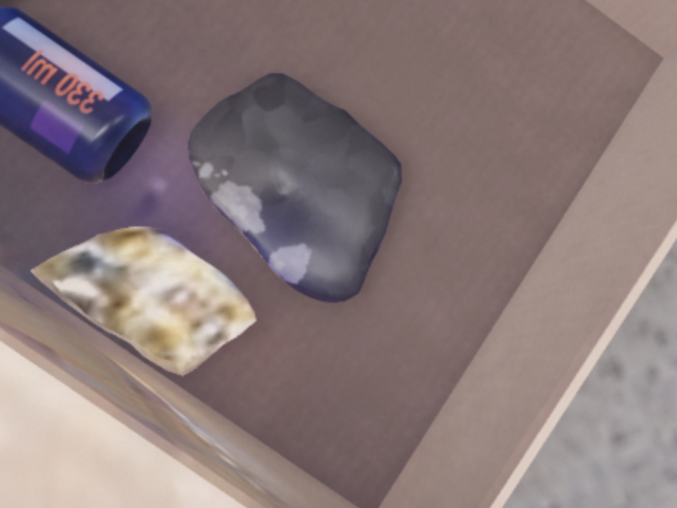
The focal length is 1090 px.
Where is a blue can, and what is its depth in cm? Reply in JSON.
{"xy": [2, 75], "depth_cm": 64.6}
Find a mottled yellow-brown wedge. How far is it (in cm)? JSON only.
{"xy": [156, 303], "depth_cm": 62.4}
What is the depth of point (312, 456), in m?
0.707
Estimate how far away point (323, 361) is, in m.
0.716
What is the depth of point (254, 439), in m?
0.686
